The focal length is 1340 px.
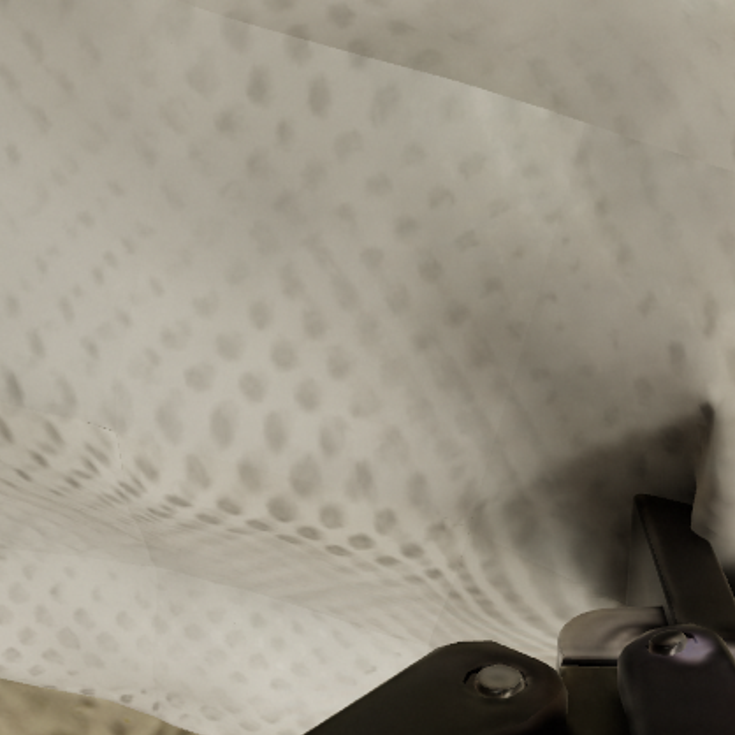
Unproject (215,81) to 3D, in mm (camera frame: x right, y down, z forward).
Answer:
(-18, -34, 163)

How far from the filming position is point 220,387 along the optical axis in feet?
0.59

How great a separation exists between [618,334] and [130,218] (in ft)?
0.21

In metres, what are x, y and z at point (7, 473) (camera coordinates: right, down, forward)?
(-0.052, 0.015, 0.197)

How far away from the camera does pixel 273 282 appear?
0.17m

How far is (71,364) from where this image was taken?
0.584 feet

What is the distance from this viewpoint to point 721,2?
0.573 feet

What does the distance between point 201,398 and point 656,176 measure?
6.6cm

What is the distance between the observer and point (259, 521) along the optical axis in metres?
0.19

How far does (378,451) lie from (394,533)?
0.02 meters

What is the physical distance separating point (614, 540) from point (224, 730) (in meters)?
0.11

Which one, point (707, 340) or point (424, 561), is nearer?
point (707, 340)

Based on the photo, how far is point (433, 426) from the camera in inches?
6.87

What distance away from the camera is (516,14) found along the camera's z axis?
0.549 feet

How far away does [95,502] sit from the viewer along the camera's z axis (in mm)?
200

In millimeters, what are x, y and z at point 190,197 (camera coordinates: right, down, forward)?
(-22, -21, 170)

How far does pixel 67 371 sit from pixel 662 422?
7.7 centimetres

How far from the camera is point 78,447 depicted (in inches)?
7.39

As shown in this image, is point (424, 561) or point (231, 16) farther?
point (424, 561)

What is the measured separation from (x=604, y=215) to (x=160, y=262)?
2.24 inches
